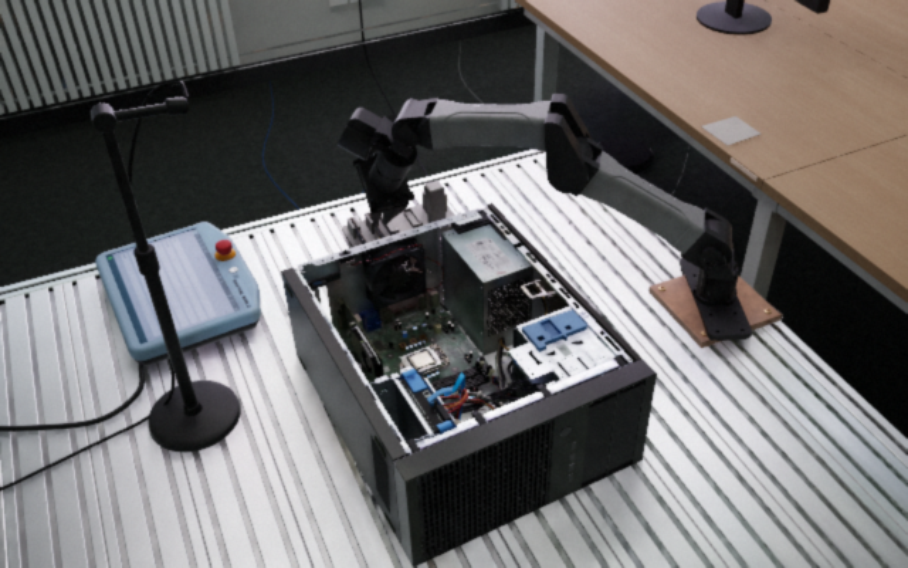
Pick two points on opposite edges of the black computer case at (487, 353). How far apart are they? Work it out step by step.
Physical span ~ 39.7 cm
Edges: (335, 425), (590, 305)
Span in the image = sqrt((590 - 335)**2 + (425 - 305)**2) = 282 px
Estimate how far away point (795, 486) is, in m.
1.25
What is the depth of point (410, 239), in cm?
142.7
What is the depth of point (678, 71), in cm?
227.9
